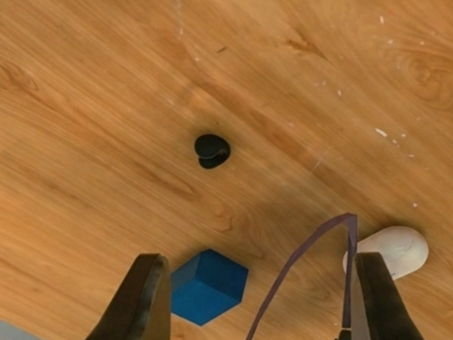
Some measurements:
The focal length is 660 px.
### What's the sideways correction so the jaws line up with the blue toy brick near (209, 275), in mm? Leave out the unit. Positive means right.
-54

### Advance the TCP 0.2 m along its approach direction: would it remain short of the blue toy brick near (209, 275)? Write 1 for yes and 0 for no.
1

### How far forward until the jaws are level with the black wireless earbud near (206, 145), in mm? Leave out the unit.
243

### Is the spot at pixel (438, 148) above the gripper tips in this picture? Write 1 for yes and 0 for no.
1

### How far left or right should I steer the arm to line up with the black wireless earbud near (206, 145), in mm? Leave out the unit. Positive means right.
-44

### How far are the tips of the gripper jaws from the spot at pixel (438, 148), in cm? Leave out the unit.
26.3

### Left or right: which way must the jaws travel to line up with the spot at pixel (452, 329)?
right

